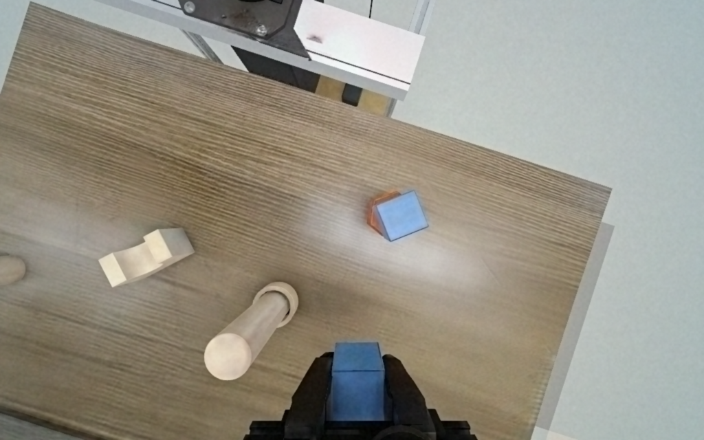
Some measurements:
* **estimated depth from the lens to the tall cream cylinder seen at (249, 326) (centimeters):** 14.5
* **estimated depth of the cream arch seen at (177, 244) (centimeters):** 20.5
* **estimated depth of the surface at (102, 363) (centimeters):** 22.2
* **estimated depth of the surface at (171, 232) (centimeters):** 20.6
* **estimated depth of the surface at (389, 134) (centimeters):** 22.2
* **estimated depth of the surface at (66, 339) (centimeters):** 22.2
